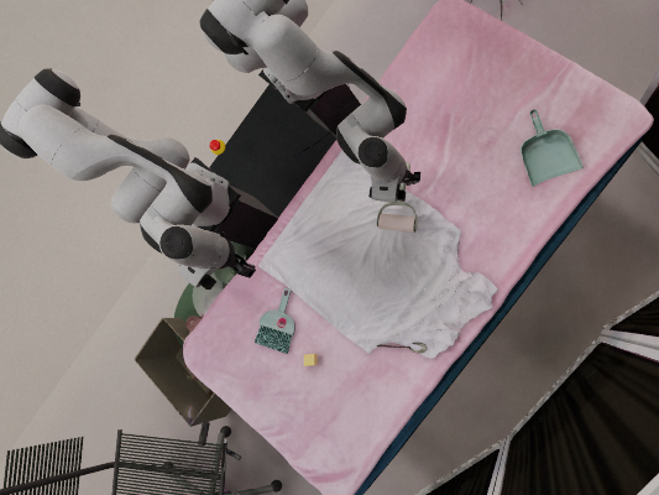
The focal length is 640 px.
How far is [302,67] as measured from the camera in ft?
4.343

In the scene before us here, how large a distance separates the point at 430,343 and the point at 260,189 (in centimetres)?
113.1

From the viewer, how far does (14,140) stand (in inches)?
55.77

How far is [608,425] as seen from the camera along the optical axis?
1.106 m

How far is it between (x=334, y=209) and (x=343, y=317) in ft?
1.059

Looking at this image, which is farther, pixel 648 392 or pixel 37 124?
pixel 37 124

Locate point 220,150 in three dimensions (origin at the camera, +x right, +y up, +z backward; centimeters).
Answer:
(-41.9, 37.4, -246.7)

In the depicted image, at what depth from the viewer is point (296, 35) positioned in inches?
51.03

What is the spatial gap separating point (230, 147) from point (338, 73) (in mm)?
1369

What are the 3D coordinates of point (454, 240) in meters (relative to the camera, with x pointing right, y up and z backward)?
(0.353, 0.019, -1.786)

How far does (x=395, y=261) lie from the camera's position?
1.836 m

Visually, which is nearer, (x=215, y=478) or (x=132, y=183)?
(x=132, y=183)

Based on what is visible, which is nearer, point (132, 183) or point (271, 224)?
point (132, 183)

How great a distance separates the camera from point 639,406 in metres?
1.027

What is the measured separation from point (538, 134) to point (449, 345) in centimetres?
63.1

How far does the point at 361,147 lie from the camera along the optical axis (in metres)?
1.457

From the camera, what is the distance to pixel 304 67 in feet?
4.350
